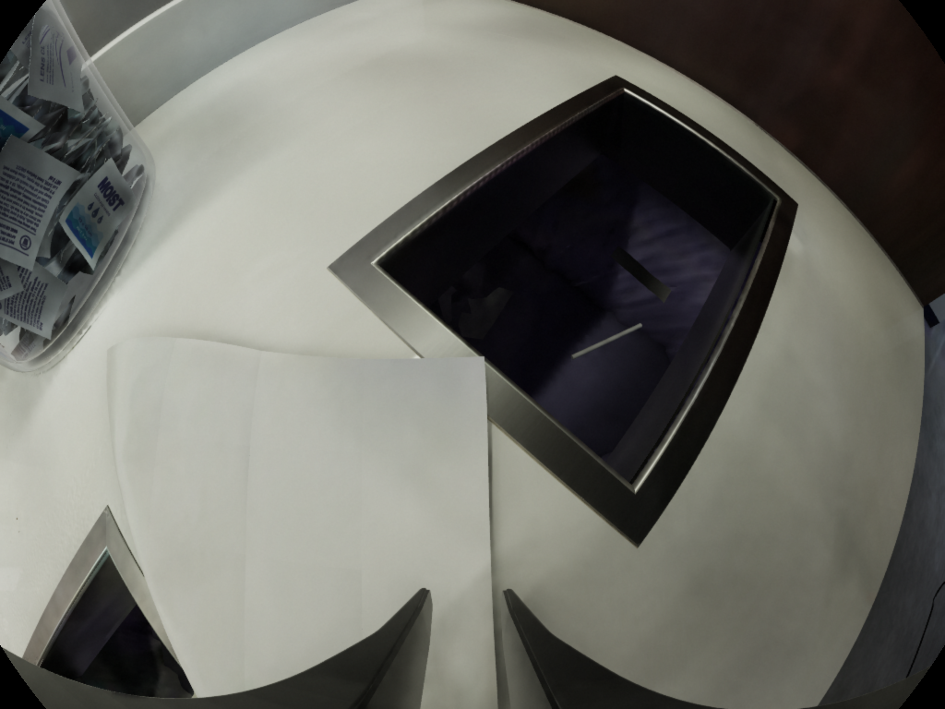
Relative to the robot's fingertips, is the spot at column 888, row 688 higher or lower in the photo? lower
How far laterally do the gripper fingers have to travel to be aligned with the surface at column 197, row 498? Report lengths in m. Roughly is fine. 0.11 meters left
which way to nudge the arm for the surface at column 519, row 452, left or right right
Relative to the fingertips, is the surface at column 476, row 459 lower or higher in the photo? higher
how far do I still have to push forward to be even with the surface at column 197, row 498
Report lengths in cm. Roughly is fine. about 3 centimeters
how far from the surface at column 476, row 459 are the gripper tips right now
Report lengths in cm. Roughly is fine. about 5 centimeters
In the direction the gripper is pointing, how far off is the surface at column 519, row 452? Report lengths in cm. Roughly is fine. about 6 centimeters
